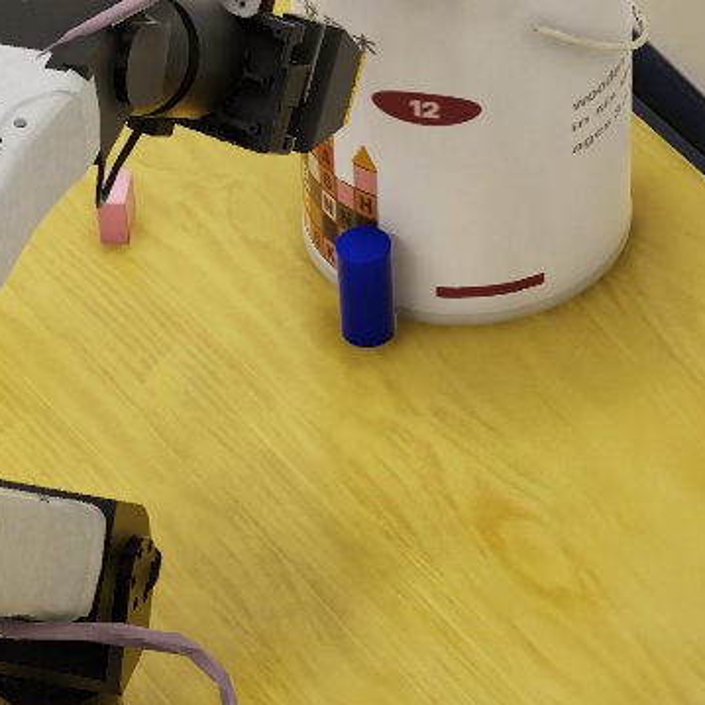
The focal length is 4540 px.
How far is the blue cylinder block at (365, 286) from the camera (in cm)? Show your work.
Real size ≈ 6.4 cm
Endpoints: (362, 226), (369, 347)
Size in the image = √((369 - 362)² + (347 - 226)²) = 121 px
Distance = focal length × real size / size in the image = 4540 × 6.4 / 121 = 240.1 cm
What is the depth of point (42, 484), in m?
2.250
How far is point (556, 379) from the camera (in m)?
2.280
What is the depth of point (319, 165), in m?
2.301
